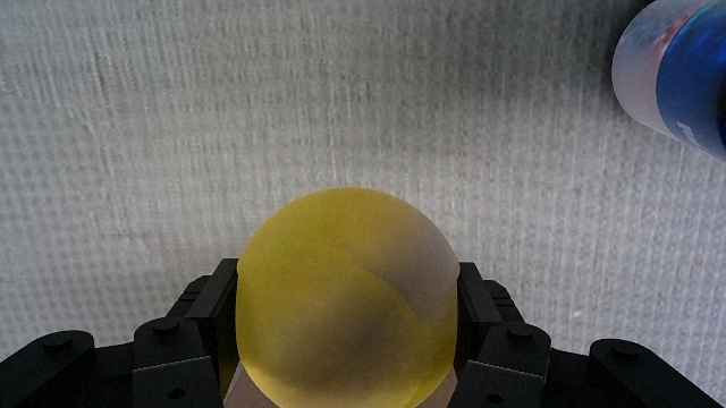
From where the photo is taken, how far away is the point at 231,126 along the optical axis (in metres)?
0.292

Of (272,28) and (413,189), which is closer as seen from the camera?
(272,28)

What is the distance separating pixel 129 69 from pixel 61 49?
3.4 centimetres

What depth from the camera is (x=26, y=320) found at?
13.21 inches

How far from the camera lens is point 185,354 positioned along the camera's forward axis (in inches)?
4.06

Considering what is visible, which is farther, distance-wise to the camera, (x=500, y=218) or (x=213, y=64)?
(x=500, y=218)

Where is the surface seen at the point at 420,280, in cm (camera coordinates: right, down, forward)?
(1.3, 1.8, 12.9)

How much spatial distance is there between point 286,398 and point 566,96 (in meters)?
0.218

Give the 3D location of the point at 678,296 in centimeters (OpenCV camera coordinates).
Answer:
(18.2, 5.3, 32.5)

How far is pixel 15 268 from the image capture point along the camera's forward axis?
0.323 m

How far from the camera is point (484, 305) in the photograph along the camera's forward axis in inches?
4.97

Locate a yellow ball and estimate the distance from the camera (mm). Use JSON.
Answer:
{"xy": [360, 270], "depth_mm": 125}

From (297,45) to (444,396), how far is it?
18.0cm

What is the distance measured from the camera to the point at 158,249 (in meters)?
0.319

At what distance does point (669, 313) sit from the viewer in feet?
1.078

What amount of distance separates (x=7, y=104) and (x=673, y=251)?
364 millimetres

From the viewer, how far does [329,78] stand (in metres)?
0.283

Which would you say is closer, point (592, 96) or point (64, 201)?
point (592, 96)
